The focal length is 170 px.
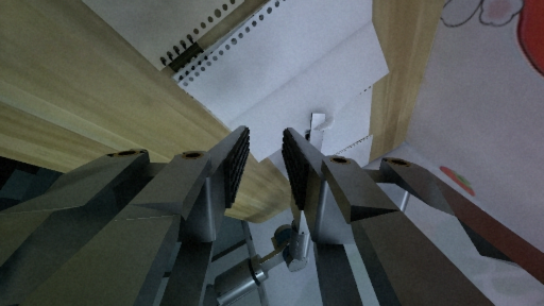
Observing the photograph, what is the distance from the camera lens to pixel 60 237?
10.64 inches

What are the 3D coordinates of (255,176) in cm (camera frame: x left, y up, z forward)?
(4.1, -5.9, 43.2)

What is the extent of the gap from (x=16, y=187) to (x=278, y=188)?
5.204 feet

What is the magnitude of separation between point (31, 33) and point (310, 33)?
10.55 inches

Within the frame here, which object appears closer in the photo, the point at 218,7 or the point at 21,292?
the point at 218,7

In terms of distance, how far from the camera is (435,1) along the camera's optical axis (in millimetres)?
257

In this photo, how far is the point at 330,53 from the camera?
0.25 m

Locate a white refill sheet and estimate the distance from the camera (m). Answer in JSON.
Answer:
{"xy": [304, 39], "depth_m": 0.222}

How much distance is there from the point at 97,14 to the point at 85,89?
0.265ft

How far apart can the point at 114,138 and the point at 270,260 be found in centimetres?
42.1

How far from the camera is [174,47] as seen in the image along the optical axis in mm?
190

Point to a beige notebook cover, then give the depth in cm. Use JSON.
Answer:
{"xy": [140, 27], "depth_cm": 16.7}

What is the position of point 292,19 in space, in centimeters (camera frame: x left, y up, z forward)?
(-2.4, 15.3, 20.0)

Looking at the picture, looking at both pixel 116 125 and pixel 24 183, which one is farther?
pixel 24 183

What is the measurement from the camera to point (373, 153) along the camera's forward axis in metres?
0.57

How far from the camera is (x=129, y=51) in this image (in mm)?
180

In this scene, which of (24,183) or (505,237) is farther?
(24,183)

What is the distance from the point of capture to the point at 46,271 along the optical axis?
242 mm

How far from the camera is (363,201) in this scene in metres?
0.03
